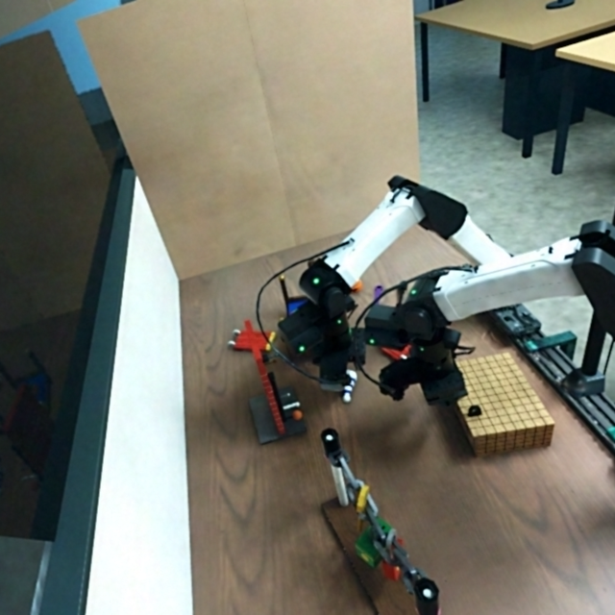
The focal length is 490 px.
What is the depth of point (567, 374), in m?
0.95
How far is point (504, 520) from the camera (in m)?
0.79
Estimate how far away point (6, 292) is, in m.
0.57
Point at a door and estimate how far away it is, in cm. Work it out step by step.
Position in the image: (282, 415)
Edges: (247, 320), (284, 438)
Apparent size = √((284 − 247)² + (438 − 320)²) = 124 px
Physical size ≈ 26.1 cm
Distance = focal length × physical size ÷ apparent size = 490 × 26.1 ÷ 124 = 103.1 cm
